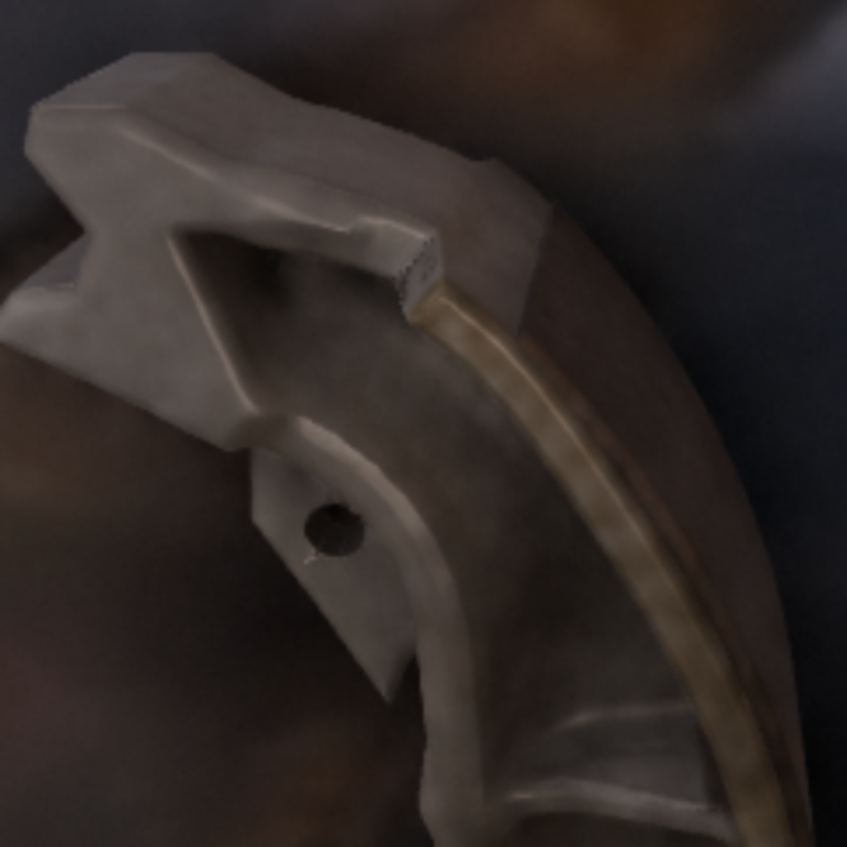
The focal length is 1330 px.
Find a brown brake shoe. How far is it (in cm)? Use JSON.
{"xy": [260, 222], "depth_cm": 7.1}
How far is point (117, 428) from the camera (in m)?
0.100
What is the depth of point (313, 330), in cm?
7.8
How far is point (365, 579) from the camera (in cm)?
8.5
